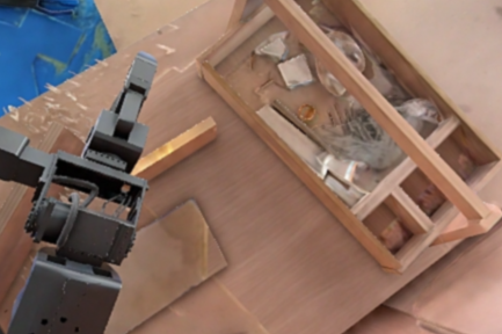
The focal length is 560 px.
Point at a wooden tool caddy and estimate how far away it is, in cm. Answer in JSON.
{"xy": [431, 174], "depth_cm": 83.4}
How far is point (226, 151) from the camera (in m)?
0.966
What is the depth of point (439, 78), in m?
1.052
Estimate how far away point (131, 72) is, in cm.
65.2
